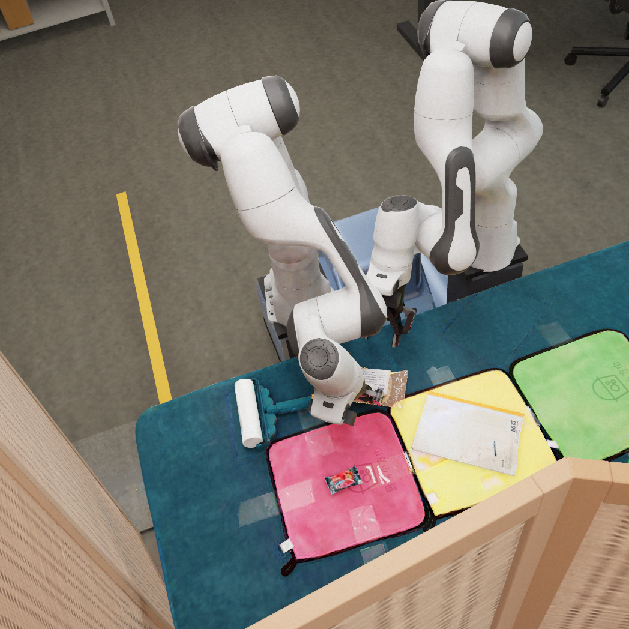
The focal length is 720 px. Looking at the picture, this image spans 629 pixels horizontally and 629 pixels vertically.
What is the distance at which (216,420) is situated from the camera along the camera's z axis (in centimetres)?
164.7

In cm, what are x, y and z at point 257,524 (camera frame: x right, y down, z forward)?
(-11.9, 43.4, 148.2)

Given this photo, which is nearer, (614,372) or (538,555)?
(538,555)

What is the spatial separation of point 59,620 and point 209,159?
744mm

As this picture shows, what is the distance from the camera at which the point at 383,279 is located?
1.470m

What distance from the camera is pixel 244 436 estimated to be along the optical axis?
1565 millimetres

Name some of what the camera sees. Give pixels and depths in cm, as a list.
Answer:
- white notebook (467,440): 154.0 cm
- yellow towel (446,479): 149.8 cm
- pink towel (371,502): 148.4 cm
- green towel (600,379): 160.7 cm

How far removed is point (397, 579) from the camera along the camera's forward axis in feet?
1.485

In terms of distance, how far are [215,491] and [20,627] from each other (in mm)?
749

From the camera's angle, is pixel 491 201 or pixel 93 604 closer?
pixel 93 604

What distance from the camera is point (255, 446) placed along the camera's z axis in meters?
1.588

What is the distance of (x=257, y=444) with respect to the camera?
1.567 metres

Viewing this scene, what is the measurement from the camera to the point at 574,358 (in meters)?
1.647

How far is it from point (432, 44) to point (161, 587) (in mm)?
1568

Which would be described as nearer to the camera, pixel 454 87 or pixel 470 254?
pixel 454 87

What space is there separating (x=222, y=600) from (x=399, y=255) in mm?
767

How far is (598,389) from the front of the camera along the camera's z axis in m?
1.591

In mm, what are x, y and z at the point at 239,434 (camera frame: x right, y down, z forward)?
(-171, 272, 1617)
